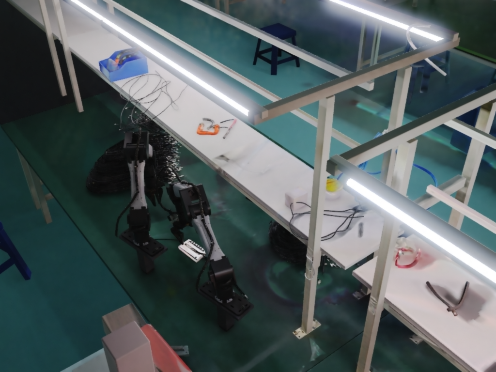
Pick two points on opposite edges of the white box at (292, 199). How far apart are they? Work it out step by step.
Actual span ≈ 9.4 cm
Edge pixels: (284, 204), (307, 192)
Span in the image = √((307 - 284)² + (204 - 192)²) = 26 px
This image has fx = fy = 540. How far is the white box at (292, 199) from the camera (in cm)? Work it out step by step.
Depth = focal length · actual span / span in the image = 540 · 9.4 / 26 = 195.2 cm
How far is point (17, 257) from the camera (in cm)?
322.7
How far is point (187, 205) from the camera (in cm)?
201.9
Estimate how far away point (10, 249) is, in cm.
316.3
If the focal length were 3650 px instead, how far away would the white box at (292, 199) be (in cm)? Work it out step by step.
Depth = focal length · actual span / span in the image = 3650 · 9.4 / 26 = 1319.6 cm
